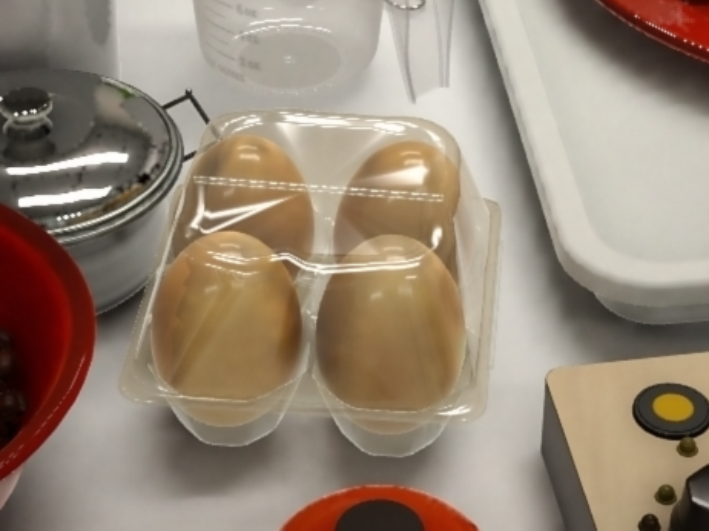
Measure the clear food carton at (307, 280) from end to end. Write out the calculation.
True span ≈ 10.8 cm
Edge pixels: (152, 269), (500, 294)
Span in pixels = sqrt((500 - 152)^2 + (294 - 269)^2) = 349 px
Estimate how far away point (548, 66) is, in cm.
83.2
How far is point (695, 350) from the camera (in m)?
0.70
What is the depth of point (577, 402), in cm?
63.7
